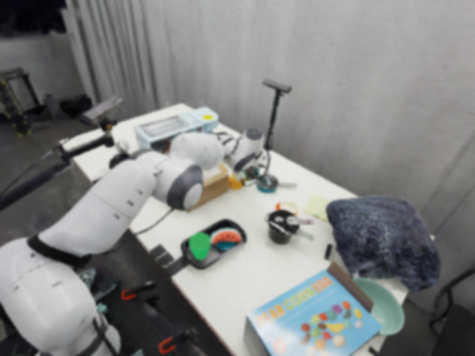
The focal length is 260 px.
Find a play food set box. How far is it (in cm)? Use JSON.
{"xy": [301, 342], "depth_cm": 61.0}
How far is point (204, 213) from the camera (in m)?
1.159
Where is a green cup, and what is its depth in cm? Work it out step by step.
Pixel: (198, 241)
Edge pixels: (199, 232), (199, 259)
Size in the image = 259 − 232 = 27 px
True size ≈ 9.4 cm
Depth = focal length × true size ÷ size in the image = 260 × 9.4 ÷ 27 = 90.5 cm
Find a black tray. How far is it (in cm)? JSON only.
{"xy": [186, 250], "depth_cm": 97.4}
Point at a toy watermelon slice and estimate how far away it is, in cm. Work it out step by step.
Pixel: (232, 237)
Edge pixels: (210, 237), (239, 234)
Size in the image = √((239 − 210)² + (237 − 234)²) = 29 px
True size ≈ 11.4 cm
Depth = focal length × true size ÷ size in the image = 260 × 11.4 ÷ 29 = 102.2 cm
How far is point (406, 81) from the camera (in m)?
1.148
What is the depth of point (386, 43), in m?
1.145
